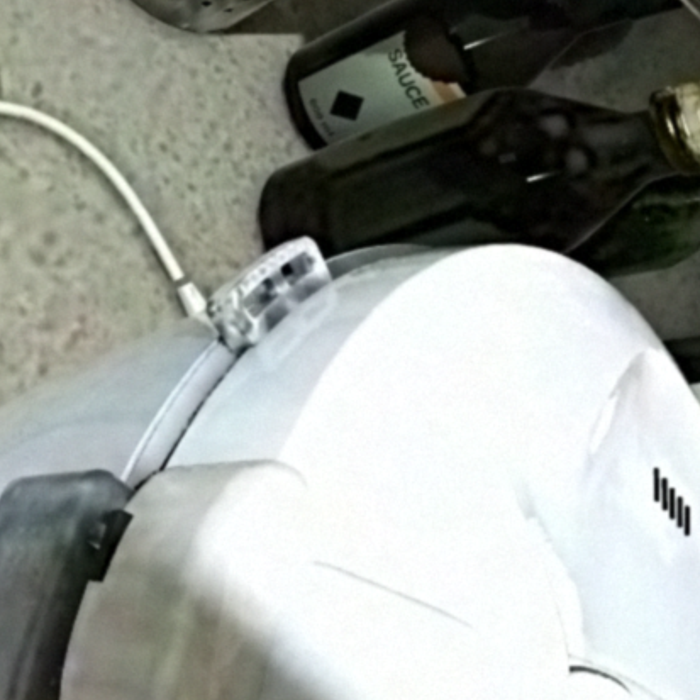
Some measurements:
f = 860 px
In this image, the depth of the spot at pixel column 482, row 253 is roughly 0.18 m.
As far as I can tell, the rice cooker at column 209, row 697 is 0.11 m from the camera.
The picture puts the spot at pixel column 87, row 131 at a depth of 0.40 m.
Measured point to point, the spot at pixel column 11, row 614 and the spot at pixel column 627, row 377 are 0.14 m apart.
For the spot at pixel column 102, row 212 versus the spot at pixel column 11, row 614, the deeper object is the spot at pixel column 102, row 212.
Relative to the camera, the spot at pixel column 627, row 377 sits at a depth of 0.20 m.
The 3D distance between the rice cooker at column 209, row 697 and the spot at pixel column 11, row 70 comes to 0.35 m.
